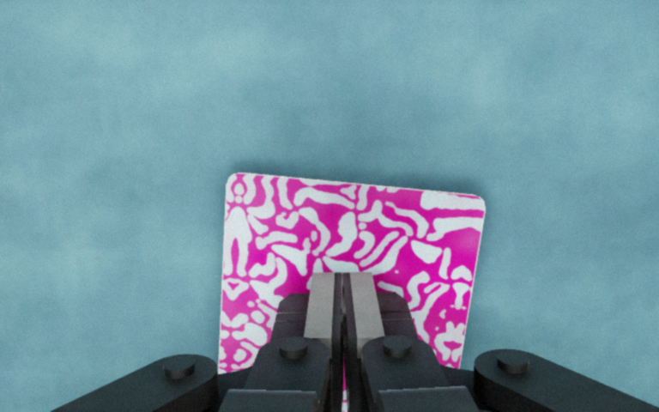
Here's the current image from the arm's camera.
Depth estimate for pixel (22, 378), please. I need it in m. 0.174m
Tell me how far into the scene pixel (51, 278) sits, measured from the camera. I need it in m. 0.165m
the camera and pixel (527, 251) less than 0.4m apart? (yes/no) yes
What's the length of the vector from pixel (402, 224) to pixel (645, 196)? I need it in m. 0.055m
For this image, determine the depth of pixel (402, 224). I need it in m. 0.155m
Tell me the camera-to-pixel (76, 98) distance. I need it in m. 0.152m
